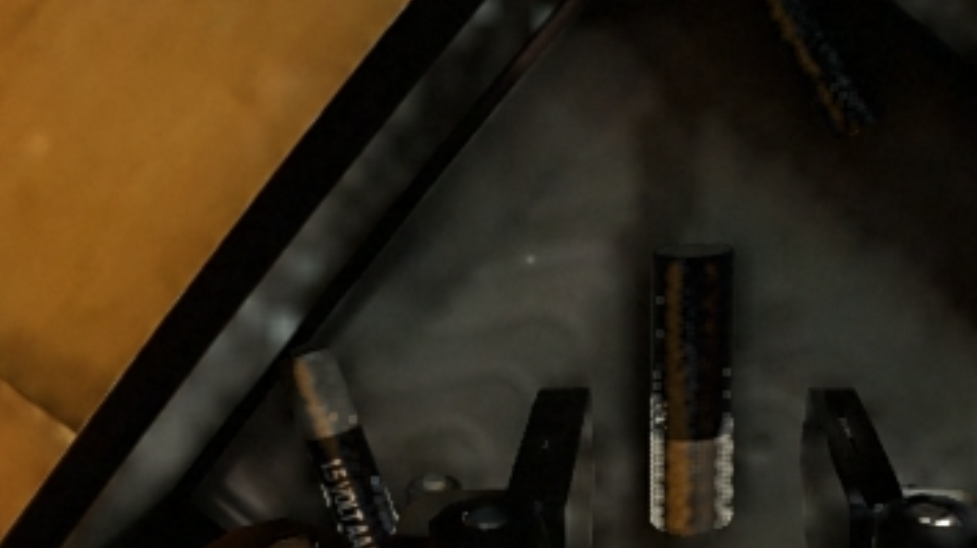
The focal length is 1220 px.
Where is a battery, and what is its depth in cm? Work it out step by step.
Pixel: (709, 294)
Edge pixels: (693, 244), (693, 534)
Apparent size = 534 - 244 = 290 px
True size ~ 4.8 cm
Depth = focal length * true size / apparent size = 1220 * 4.8 / 290 = 20.2 cm
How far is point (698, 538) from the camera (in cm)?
21.4
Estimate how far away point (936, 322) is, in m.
0.207
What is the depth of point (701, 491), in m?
0.202
